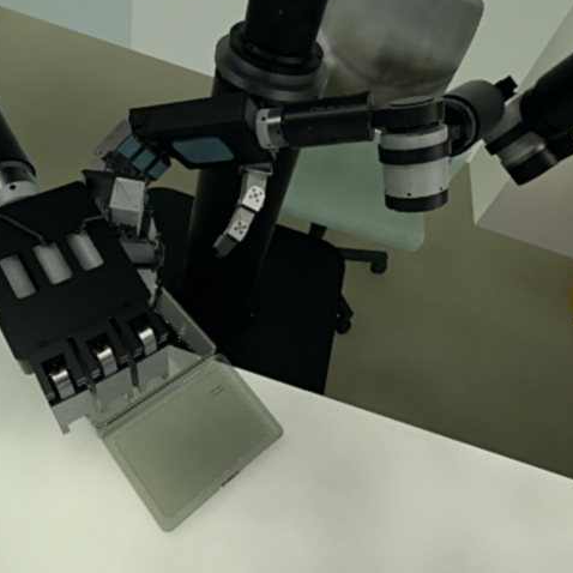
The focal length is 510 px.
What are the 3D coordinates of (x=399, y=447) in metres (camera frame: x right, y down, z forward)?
(0.138, 0.197, 0.639)

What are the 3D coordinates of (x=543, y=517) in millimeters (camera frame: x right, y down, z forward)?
(305, 274, 633)

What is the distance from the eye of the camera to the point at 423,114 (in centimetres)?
48.5

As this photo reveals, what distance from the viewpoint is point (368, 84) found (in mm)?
1562

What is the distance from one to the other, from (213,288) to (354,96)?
1.812 feet

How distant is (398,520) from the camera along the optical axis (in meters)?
0.58

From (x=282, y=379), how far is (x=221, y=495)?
1.655ft

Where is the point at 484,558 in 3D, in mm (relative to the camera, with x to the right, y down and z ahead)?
(217, 298, 584)

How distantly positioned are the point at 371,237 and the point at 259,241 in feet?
1.73

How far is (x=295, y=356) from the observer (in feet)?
3.58

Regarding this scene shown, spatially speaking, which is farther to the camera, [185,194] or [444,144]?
[185,194]

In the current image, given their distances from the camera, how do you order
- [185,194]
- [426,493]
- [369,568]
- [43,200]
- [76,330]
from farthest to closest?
[185,194], [426,493], [369,568], [43,200], [76,330]

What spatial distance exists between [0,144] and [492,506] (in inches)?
25.31

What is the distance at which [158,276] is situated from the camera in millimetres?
1126

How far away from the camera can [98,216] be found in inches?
15.13

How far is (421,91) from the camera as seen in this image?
1528 mm

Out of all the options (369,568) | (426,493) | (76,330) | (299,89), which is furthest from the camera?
(299,89)

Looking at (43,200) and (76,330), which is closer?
(76,330)

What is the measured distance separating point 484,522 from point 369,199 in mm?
916

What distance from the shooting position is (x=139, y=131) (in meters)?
0.58

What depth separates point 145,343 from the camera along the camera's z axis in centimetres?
35.8

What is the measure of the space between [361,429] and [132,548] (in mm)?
292

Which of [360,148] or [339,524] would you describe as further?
[360,148]
